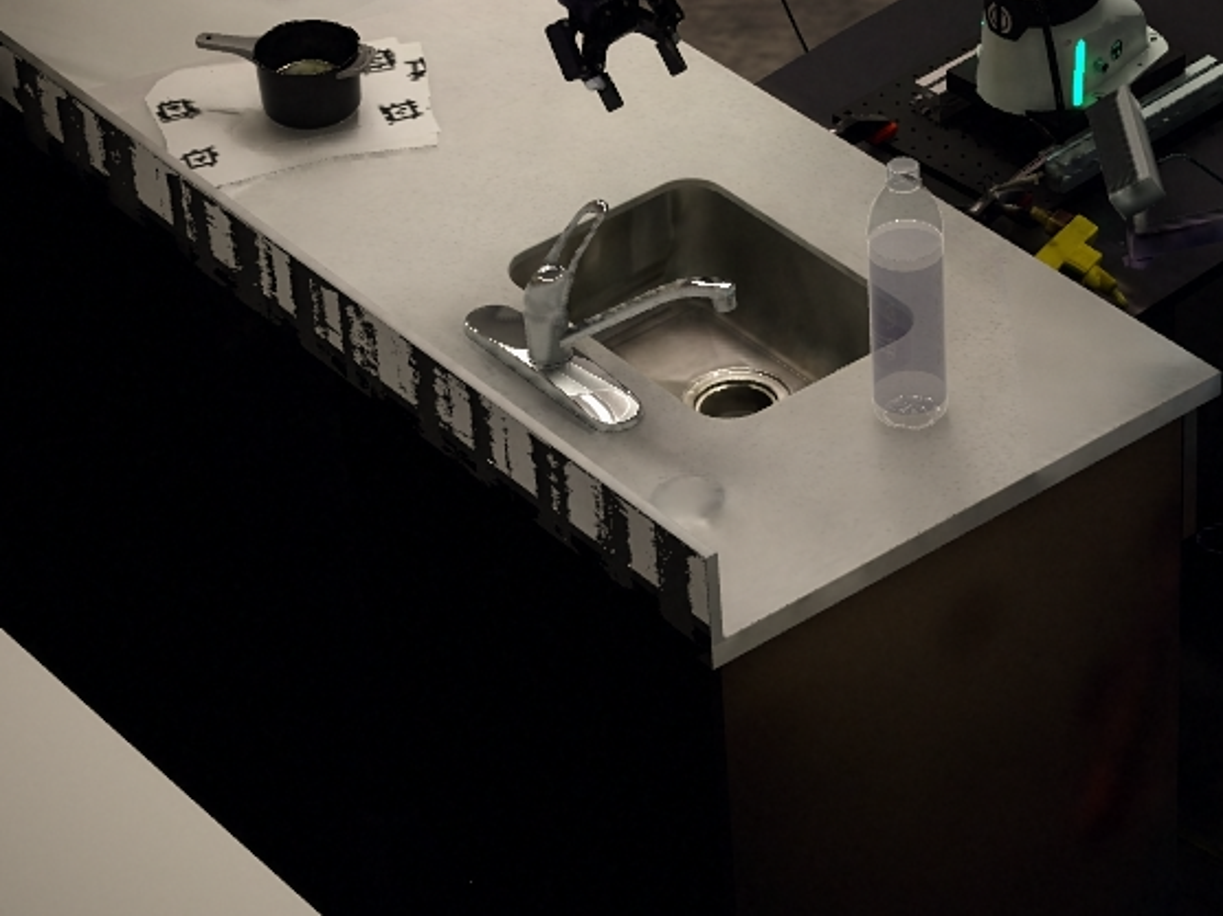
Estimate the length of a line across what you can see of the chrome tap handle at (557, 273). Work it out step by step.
Real size ≈ 13.3 cm
Endpoints: (536, 331), (582, 206)
Size in the image = sqrt((582 - 536)^2 + (331 - 206)^2) = 133 px
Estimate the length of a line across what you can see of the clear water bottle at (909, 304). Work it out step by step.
Real size ≈ 7.2 cm
Endpoints: (869, 306), (945, 303)
Size in the image = sqrt((945 - 869)^2 + (306 - 303)^2) = 76 px
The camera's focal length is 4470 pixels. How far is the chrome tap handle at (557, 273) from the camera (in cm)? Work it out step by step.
Depth = focal length * real size / size in the image = 4470 * 13.3 / 133 = 447.0 cm
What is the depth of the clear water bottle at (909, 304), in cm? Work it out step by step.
Depth = focal length * real size / size in the image = 4470 * 7.2 / 76 = 423.5 cm
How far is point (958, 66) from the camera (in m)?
4.951
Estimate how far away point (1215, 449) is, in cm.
536.6
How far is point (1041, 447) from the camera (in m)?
4.264
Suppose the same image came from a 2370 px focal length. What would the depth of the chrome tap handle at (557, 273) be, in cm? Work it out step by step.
Depth = focal length * real size / size in the image = 2370 * 13.3 / 133 = 237.0 cm
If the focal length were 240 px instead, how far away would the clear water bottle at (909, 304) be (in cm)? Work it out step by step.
Depth = focal length * real size / size in the image = 240 * 7.2 / 76 = 22.7 cm
